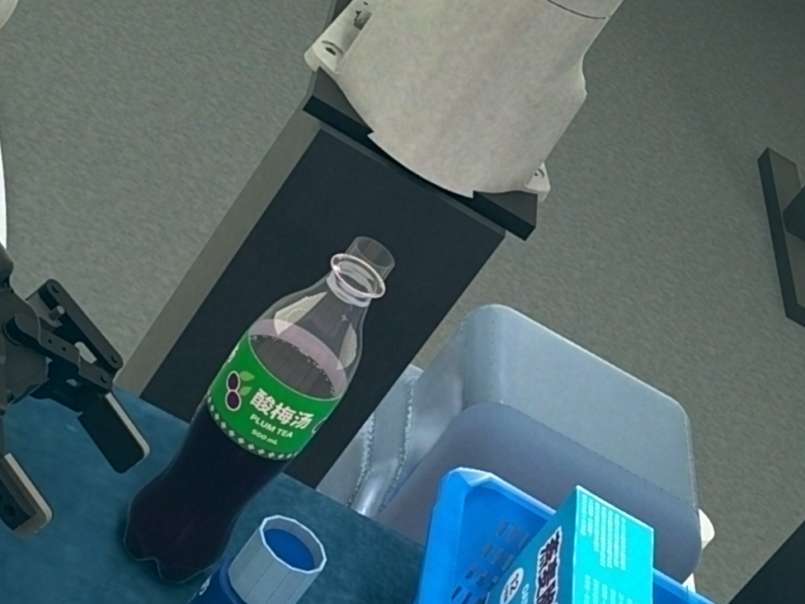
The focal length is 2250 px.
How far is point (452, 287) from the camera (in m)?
1.478
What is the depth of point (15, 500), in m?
1.065
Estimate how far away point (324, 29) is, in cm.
153.9
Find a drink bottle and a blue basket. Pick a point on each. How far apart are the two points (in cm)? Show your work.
Drink bottle: pixel (248, 447), depth ~ 121.5 cm
Blue basket: pixel (476, 510), depth ~ 133.6 cm
Gap in the image plane ~ 13.8 cm
Depth gap = 133.6 - 121.5 = 12.1 cm
Total distance = sqrt(gap in the image plane**2 + depth gap**2) = sqrt(13.8**2 + 12.1**2) = 18.4 cm
